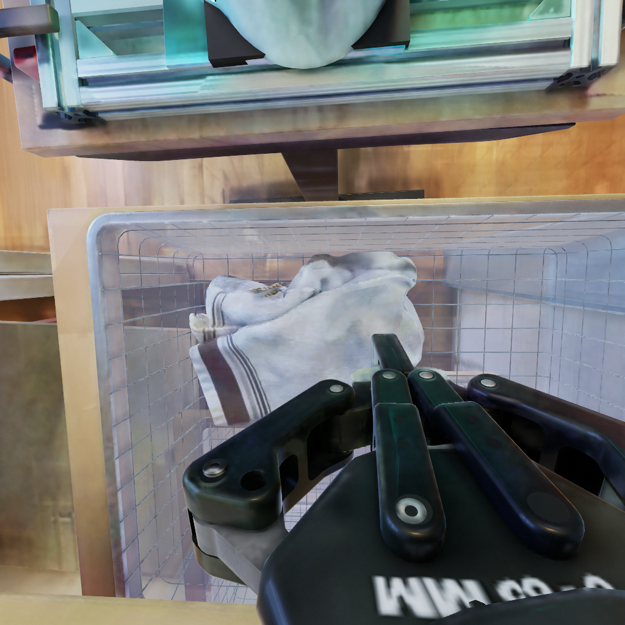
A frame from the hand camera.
Q: Work out whether the spot at x=615, y=441 or the spot at x=282, y=36 is the more distant one.
A: the spot at x=282, y=36
Q: The spot at x=598, y=155: how much farther than the spot at x=398, y=277, in m? Round it.
A: 0.67 m
Q: Find out if the spot at x=50, y=550 is farther than 2 m from the camera
A: no
Q: Estimate depth: the spot at x=398, y=66. Give it in m. Round it.
A: 0.32 m
Q: Depth reading at the spot at x=214, y=25, in m? Round it.
A: 0.31 m
Q: How far is it from the spot at x=598, y=155 over to the spot at x=214, y=25, in m? Round it.
A: 1.27 m
Q: Distance of the spot at x=615, y=441 relative to the spot at x=398, y=277, in m? Round it.
A: 0.37 m
